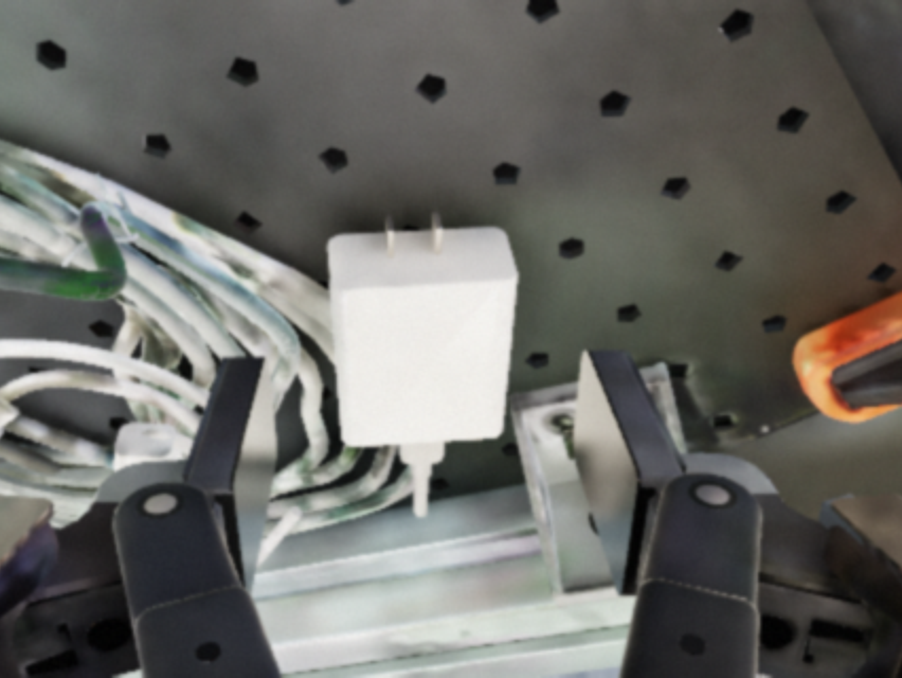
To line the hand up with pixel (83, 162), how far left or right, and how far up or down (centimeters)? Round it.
7 to the left and 3 up

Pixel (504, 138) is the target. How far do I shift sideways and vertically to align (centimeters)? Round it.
2 to the right and 3 up

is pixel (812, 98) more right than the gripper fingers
yes

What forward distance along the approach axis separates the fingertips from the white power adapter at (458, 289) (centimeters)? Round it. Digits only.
3

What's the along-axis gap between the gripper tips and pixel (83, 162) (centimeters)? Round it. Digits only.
4

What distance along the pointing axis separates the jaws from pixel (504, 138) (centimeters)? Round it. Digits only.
4

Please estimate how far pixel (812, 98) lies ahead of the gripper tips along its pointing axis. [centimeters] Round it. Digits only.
4

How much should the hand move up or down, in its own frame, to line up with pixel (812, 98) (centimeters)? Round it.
4 up

